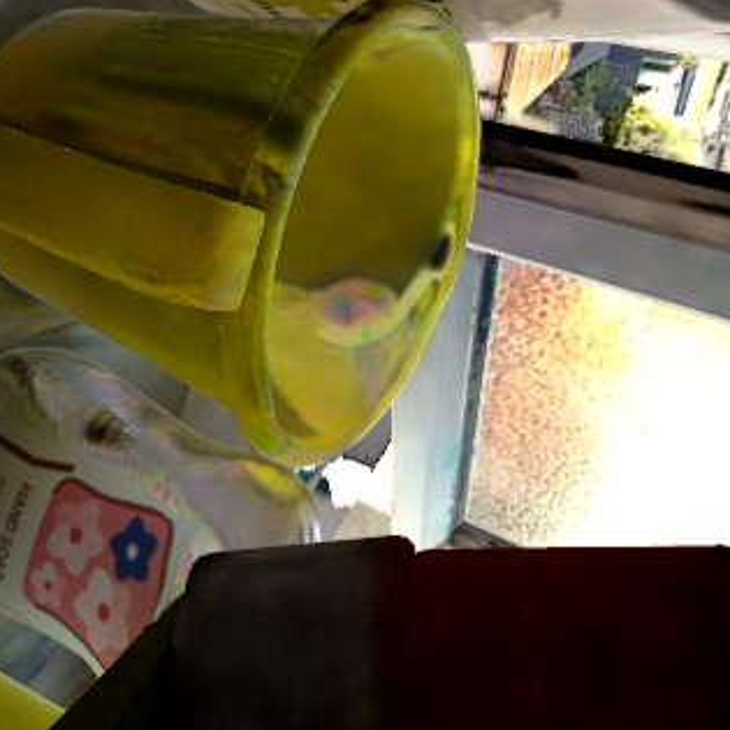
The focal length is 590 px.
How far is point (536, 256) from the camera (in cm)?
34.2
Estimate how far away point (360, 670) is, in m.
0.07
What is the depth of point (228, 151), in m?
0.14
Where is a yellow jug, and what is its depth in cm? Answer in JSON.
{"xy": [123, 205], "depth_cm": 11.1}
